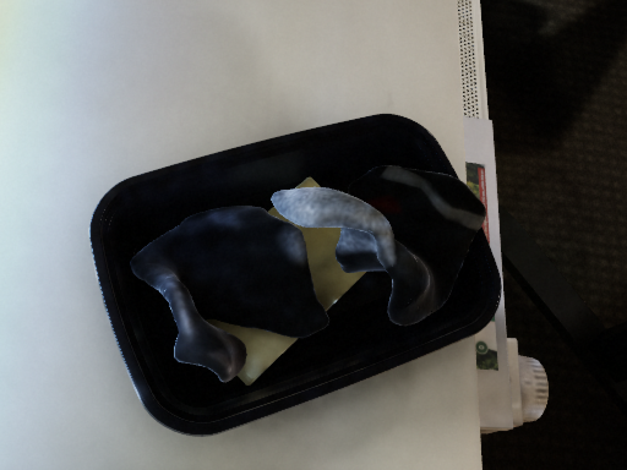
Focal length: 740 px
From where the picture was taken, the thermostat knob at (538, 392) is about 67 cm away.
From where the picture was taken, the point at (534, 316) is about 138 cm away.
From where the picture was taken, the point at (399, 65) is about 54 cm away.
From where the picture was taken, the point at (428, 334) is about 43 cm away.
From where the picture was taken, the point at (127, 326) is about 39 cm away.
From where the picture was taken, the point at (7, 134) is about 45 cm away.
